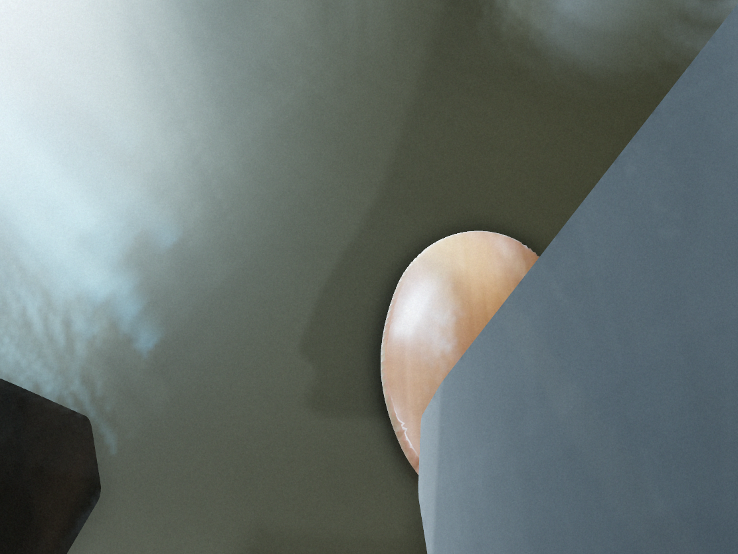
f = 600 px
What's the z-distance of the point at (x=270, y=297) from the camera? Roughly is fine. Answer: 6 inches
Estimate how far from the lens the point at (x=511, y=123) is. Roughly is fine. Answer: 7 inches
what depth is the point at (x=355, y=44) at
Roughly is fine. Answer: 7 inches
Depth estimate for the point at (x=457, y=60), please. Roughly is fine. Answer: 7 inches
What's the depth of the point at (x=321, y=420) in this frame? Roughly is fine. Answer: 5 inches
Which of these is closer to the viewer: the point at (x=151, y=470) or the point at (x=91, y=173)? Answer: the point at (x=151, y=470)
